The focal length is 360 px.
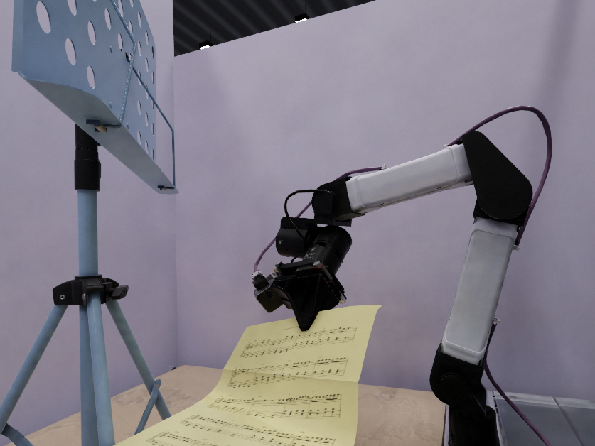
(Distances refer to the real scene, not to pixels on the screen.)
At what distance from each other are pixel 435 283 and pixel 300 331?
45.7 centimetres

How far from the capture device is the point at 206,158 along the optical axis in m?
1.079

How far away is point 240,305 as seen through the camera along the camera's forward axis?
100.7cm

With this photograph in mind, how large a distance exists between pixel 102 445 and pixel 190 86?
39.20 inches

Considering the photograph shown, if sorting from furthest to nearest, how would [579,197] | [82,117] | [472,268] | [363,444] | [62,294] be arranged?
[579,197], [363,444], [472,268], [62,294], [82,117]

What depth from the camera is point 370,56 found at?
885mm

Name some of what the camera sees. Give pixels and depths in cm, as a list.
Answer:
- yellow sheet music page (258, 414): 38.8 cm
- light blue music stand (107, 113): 28.9 cm

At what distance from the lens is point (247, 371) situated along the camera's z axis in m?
0.450

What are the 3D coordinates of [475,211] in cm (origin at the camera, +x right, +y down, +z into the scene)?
(23.9, -1.6, 47.2)

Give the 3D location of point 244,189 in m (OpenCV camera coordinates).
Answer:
(-0.143, -0.091, 1.019)

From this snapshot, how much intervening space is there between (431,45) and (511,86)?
202mm

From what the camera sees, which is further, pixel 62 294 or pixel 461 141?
pixel 461 141

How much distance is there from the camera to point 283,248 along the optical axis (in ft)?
2.047

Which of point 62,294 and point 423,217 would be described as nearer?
point 62,294

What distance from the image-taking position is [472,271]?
18.88 inches

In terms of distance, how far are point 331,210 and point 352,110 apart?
434mm

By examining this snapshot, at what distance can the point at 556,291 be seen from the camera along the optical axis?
699mm

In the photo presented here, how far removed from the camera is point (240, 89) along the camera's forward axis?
3.411ft
